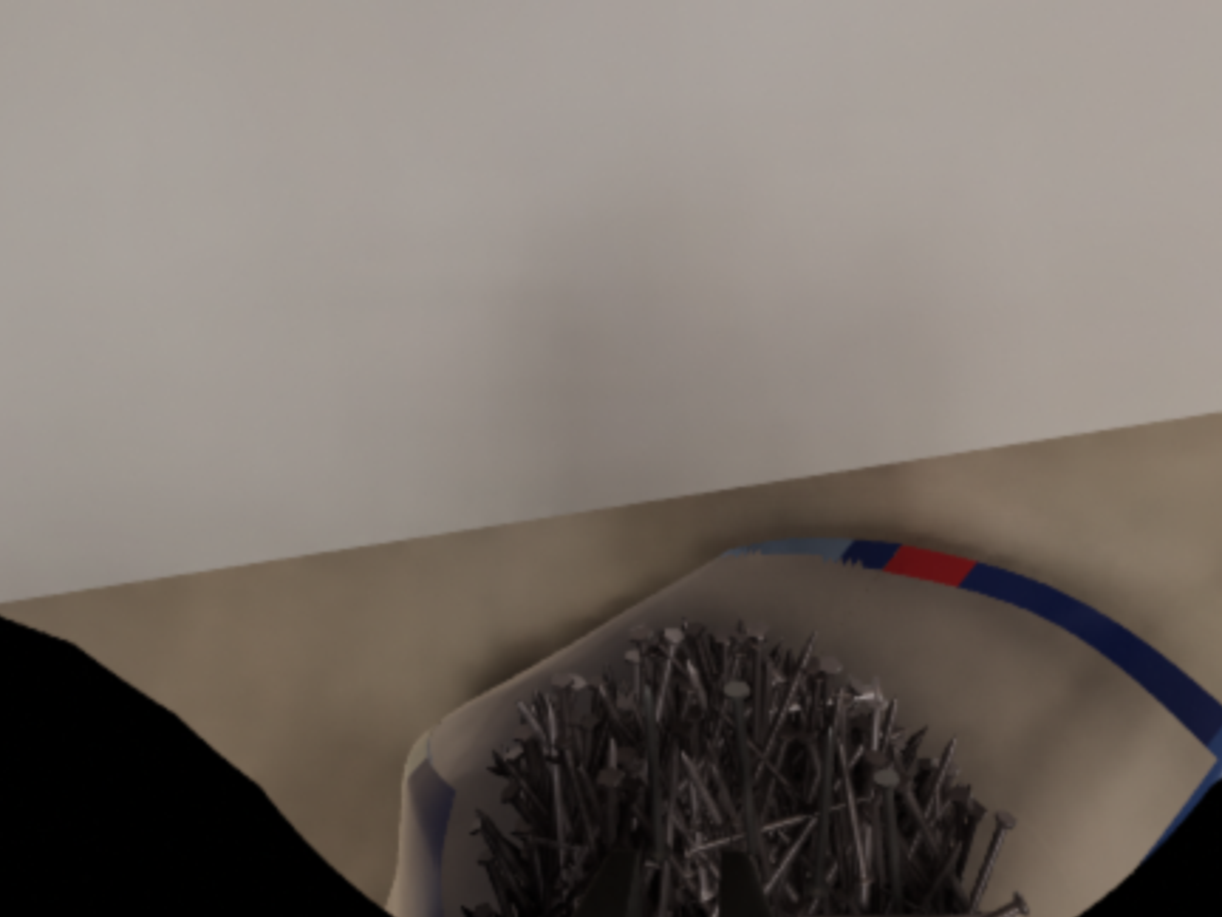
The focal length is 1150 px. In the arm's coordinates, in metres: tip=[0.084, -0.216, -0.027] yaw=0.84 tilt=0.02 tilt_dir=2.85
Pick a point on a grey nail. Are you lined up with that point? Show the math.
Grey nail: pixel (657, 825)
Spot straight below the gripper: (694, 687)
Error right in the image ≈ -0.005 m
Error up in the image ≈ -0.020 m
Image right, in the arm's axes = (cos(yaw), sin(yaw)) = (cos(0.84), sin(0.84)) = (0.667, 0.745)
Image up, in the arm's axes = (-sin(yaw), cos(yaw)) = (-0.745, 0.667)
Move = error right × image right + error up × image up = -0.005 × (0.667, 0.745) + (-0.020) × (-0.745, 0.667) = (0.012, -0.017) m
Goal = tip + move = (0.084, -0.216) + (0.012, -0.017) = (0.096, -0.233) m
Length of the move = √(0.012² + (-0.017)²) = 0.021 m
Lined up (within 0.02 m)? 0.021 ≥ 0.02, so no
